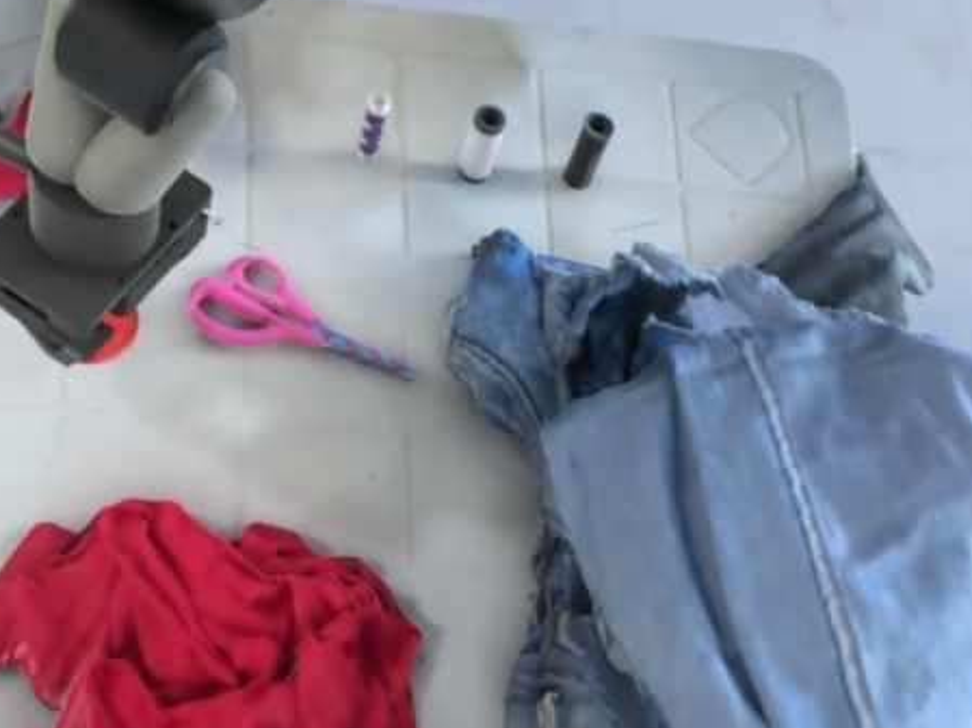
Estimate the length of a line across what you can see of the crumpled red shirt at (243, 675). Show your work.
Real size ≈ 18.6 cm
Opposite edges: (26, 678), (410, 673)
Size in the image = √((410 - 26)² + (678 - 673)²) = 384 px
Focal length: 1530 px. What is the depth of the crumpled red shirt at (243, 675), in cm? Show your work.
Depth = focal length × real size / size in the image = 1530 × 18.6 / 384 = 74.1 cm
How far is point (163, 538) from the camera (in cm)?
77.6
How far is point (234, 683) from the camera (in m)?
0.742
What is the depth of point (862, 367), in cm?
84.5
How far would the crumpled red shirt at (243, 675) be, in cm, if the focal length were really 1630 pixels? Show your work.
Depth = focal length × real size / size in the image = 1630 × 18.6 / 384 = 79.0 cm
